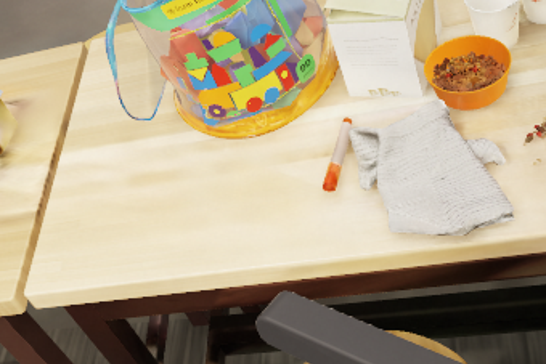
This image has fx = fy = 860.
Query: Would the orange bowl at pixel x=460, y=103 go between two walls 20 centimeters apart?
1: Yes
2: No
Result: 1
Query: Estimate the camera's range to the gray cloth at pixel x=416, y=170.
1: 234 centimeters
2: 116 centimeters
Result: 2
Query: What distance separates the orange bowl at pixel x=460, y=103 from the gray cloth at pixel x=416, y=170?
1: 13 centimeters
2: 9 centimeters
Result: 1
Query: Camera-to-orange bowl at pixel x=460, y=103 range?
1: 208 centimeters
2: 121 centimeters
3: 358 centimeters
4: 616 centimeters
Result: 2
